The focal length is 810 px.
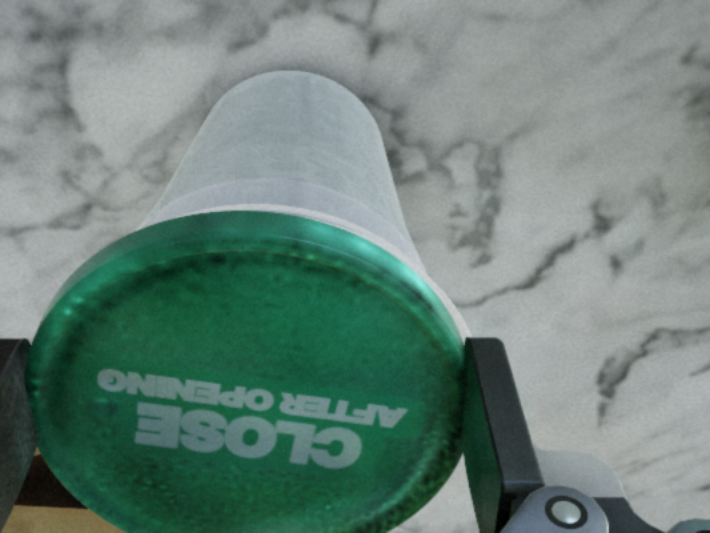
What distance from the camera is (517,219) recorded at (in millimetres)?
297

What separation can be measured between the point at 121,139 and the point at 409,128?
3.90 inches

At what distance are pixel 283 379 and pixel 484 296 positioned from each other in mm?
179

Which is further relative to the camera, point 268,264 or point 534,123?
point 534,123

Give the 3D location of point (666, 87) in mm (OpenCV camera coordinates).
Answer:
(102, -59, 268)

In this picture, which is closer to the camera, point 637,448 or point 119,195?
point 119,195

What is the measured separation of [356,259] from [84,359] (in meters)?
0.054

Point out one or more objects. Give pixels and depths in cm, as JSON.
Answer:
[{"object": "green lid", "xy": [169, 413], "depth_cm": 15.4}]

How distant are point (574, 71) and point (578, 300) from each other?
0.095m

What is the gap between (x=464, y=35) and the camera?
258 millimetres

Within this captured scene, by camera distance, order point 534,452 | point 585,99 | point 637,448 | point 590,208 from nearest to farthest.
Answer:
1. point 534,452
2. point 585,99
3. point 590,208
4. point 637,448

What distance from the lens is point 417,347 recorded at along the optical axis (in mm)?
147

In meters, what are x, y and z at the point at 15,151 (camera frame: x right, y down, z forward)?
(-0.119, -0.040, 0.279)

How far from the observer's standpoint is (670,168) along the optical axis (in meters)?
0.286

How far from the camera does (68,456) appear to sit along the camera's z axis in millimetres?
160

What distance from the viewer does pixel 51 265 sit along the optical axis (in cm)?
30.7

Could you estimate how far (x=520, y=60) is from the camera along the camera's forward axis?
263 millimetres

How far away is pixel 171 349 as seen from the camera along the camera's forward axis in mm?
146
